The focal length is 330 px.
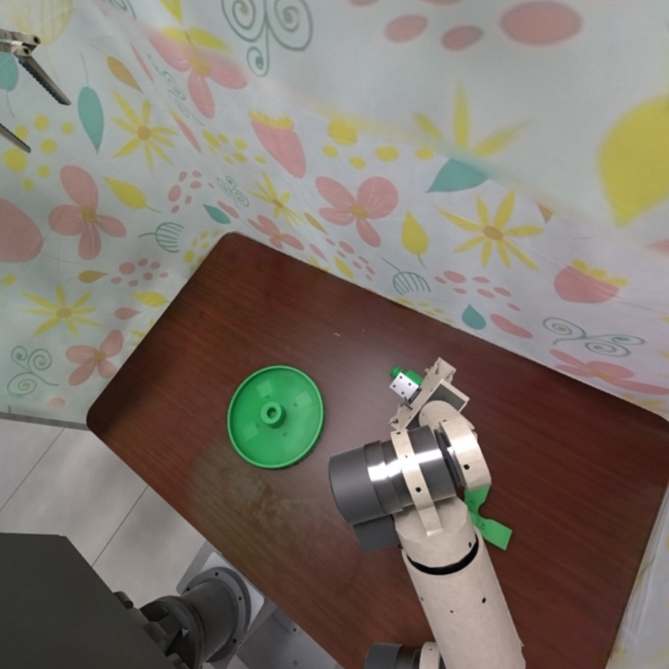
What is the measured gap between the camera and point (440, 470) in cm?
24.9

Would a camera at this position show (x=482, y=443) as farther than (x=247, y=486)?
No

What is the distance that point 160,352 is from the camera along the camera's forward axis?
2.634 ft

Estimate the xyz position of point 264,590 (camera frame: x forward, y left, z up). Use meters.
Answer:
(0.571, 0.124, -0.451)

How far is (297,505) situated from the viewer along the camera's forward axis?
2.017 ft

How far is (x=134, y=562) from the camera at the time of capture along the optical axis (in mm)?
1320

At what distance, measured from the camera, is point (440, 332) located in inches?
27.33

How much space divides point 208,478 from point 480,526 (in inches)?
20.04

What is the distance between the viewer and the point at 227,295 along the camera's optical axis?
2.728 feet

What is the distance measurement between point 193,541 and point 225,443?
94.2 centimetres

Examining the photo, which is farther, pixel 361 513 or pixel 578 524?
pixel 578 524

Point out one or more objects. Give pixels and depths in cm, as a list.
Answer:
- green round plate (290, 412): 67.9 cm

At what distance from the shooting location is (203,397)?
735mm

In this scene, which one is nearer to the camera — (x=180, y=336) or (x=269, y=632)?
(x=180, y=336)

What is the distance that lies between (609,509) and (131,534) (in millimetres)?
1647

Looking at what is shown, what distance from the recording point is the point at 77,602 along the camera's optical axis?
12.43 inches

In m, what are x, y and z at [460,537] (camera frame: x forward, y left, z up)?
(0.256, -0.096, -0.157)

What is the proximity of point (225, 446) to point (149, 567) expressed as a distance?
107.9 cm
